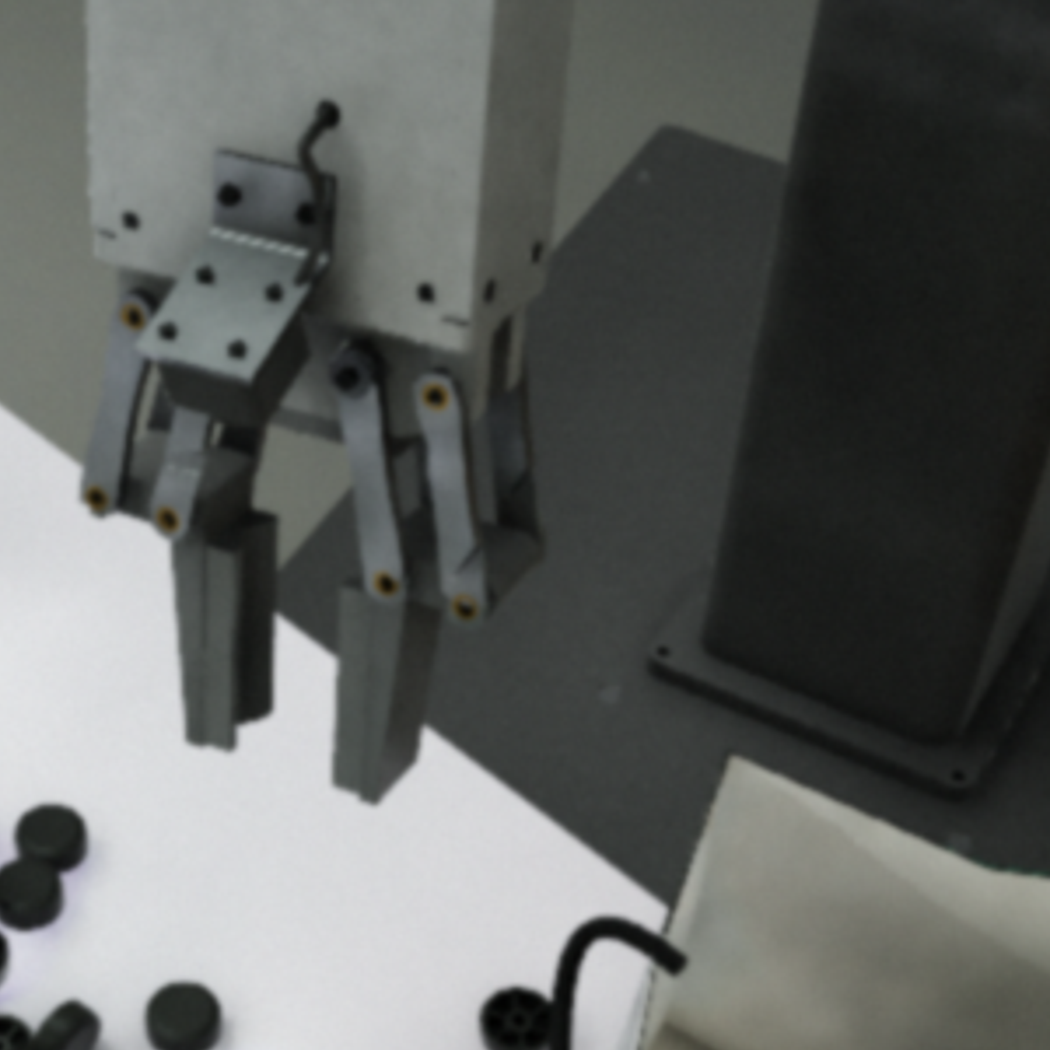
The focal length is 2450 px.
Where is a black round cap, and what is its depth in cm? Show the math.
Pixel: (169, 1016)
Edge pixels: (143, 1020), (224, 1020)
Size in the image = 224 - 143 = 81 px
Actual size ≈ 2.3 cm
Depth = focal length × actual size / size in the image = 2450 × 2.3 / 81 = 69.6 cm
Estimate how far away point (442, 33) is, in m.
0.460
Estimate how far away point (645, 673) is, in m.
1.251
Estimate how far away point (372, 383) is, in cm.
51.0
